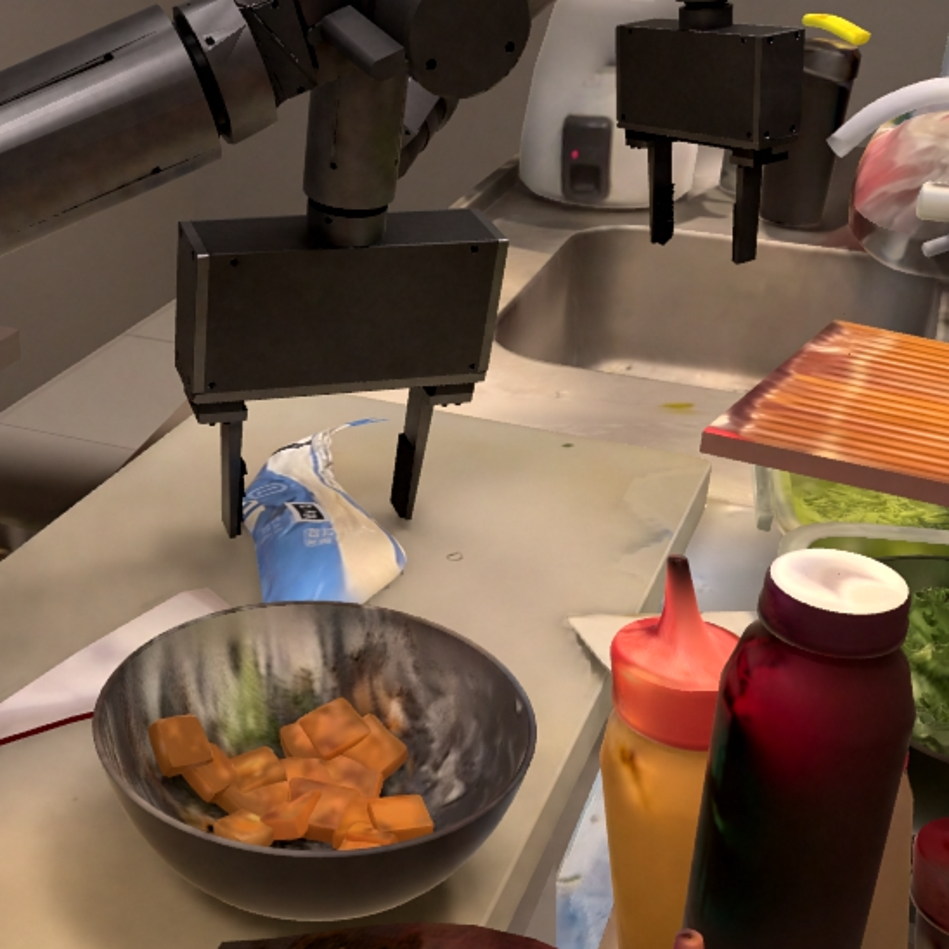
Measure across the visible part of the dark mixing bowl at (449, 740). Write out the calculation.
Physical size: about 16.7 cm
Edges: (100, 761), (531, 761)
Size in the image = 531 - 100 = 431 px
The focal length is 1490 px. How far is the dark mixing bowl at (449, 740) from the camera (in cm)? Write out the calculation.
Distance from the camera = focal length * physical size / size in the image = 1490 * 16.7 / 431 = 57.7 cm
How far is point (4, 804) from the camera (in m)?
0.640
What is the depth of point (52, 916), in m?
0.579
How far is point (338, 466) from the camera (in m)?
0.943
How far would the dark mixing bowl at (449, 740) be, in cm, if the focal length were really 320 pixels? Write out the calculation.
Distance from the camera = focal length * physical size / size in the image = 320 * 16.7 / 431 = 12.4 cm
